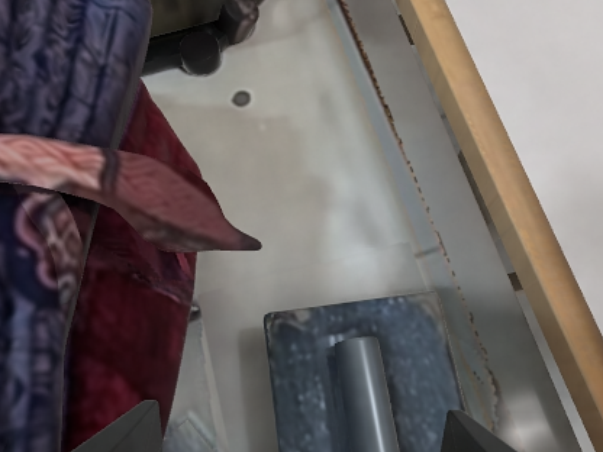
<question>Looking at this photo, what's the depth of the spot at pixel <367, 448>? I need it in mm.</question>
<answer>About 236 millimeters.</answer>
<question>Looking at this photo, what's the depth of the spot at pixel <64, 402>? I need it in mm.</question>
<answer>About 177 millimeters.</answer>
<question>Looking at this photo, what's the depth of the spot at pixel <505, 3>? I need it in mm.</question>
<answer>About 289 millimeters.</answer>
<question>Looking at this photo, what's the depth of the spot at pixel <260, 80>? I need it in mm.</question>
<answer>About 398 millimeters.</answer>
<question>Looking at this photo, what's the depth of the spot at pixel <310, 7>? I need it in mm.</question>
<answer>About 426 millimeters.</answer>
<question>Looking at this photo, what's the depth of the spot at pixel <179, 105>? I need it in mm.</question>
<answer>About 389 millimeters.</answer>
